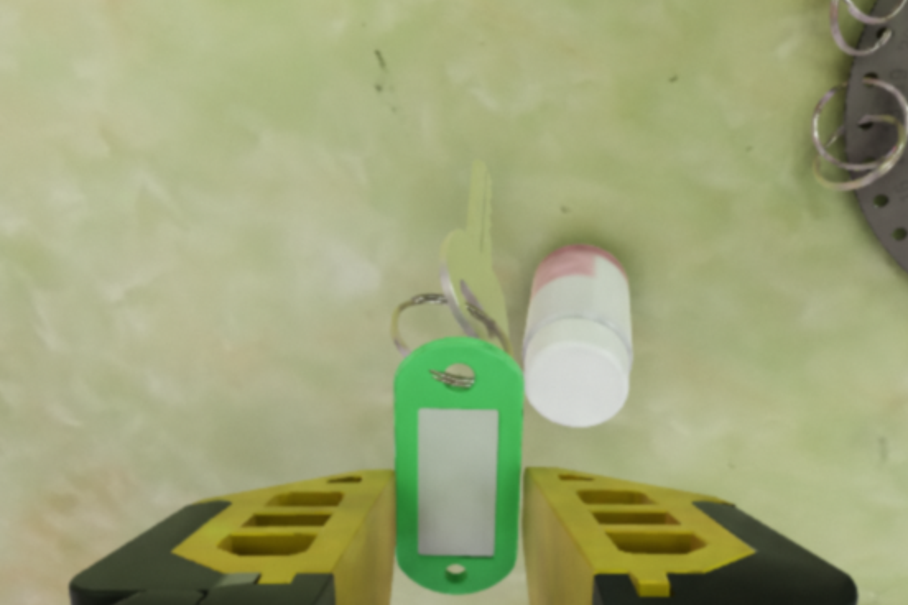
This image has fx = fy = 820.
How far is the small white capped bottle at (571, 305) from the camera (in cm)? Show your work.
Physical span: about 2.7 cm
Edge pixels: (529, 301), (629, 311)
Span in the image = sqrt((629 - 529)^2 + (311 - 301)^2) = 100 px
Depth = focal length * physical span / span in the image = 820 * 2.7 / 100 = 22.1 cm
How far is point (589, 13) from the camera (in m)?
0.213
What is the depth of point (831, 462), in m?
0.258
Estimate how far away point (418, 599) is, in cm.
31.4
